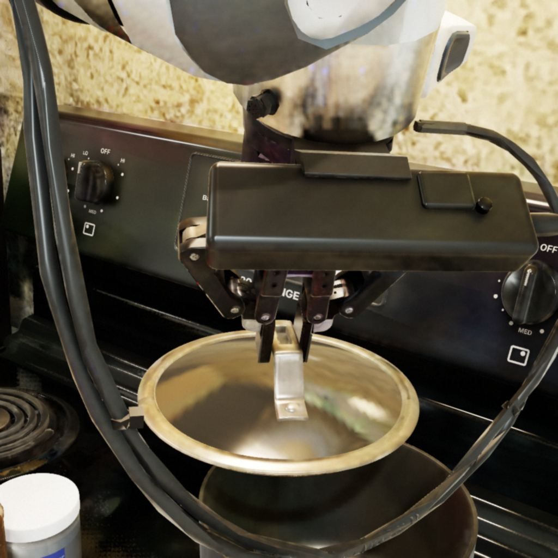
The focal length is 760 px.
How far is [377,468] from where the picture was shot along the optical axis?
56.6 centimetres

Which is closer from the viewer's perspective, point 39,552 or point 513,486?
point 39,552

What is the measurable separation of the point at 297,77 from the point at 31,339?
718 millimetres

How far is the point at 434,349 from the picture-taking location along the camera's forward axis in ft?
2.04

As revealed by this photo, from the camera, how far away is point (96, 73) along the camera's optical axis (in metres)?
0.91

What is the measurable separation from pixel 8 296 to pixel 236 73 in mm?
861

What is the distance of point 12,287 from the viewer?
3.670 feet

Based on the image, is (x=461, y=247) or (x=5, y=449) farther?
(x=5, y=449)

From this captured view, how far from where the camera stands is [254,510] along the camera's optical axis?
0.57 m

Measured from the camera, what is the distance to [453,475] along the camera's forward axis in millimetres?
380

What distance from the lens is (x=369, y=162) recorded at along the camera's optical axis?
0.30 m

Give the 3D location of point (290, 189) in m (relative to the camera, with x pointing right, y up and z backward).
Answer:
(0.005, 0.035, -0.295)

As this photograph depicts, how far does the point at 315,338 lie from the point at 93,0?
36.3 cm

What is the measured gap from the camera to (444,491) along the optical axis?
0.37m

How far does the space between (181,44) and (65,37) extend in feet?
2.54

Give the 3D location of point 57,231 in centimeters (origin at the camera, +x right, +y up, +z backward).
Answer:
(-6.1, 1.3, -20.9)

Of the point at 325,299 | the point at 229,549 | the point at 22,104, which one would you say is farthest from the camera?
the point at 22,104
